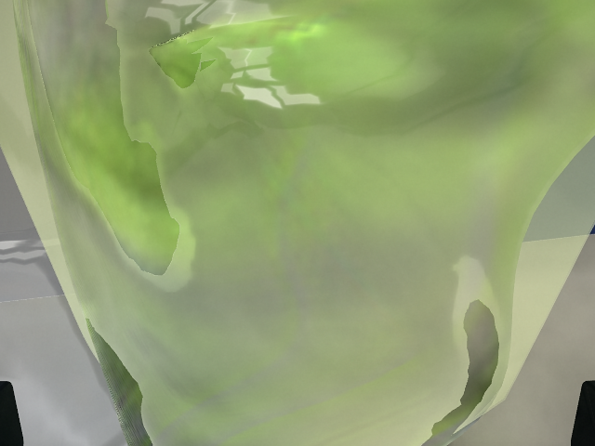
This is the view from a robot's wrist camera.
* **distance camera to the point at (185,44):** 7.4 centimetres
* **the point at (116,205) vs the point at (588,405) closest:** The point at (116,205)
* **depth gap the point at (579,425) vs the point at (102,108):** 4.9 centimetres
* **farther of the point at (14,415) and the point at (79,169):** The point at (14,415)
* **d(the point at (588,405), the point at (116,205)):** 7.9 centimetres
